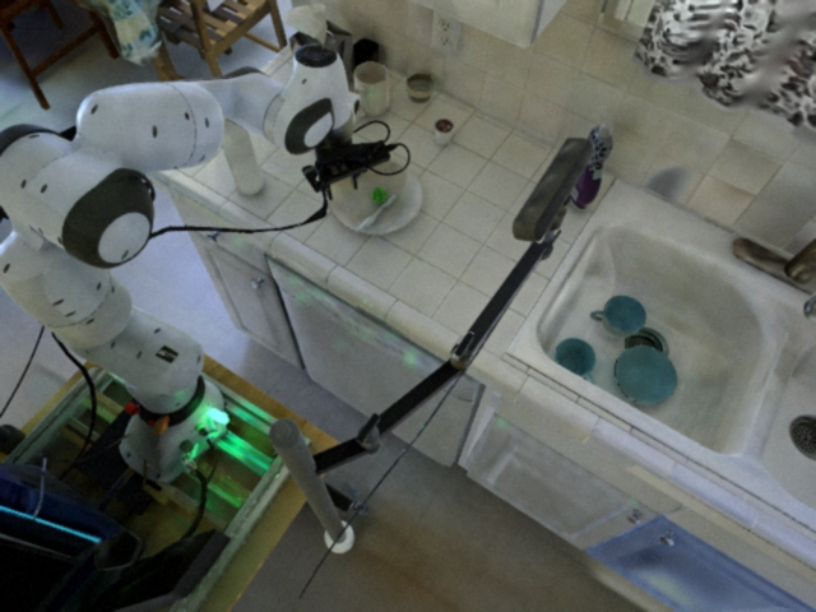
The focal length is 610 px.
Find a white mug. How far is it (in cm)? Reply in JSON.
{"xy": [371, 100], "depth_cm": 149.7}
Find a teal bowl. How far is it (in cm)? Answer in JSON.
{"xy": [649, 383], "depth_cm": 141.8}
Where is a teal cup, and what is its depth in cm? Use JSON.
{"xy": [625, 318], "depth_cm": 149.1}
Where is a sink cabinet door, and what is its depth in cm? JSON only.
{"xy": [555, 488], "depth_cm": 154.9}
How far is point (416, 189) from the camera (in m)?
1.404
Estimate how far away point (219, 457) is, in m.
1.275
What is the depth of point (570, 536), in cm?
180.3
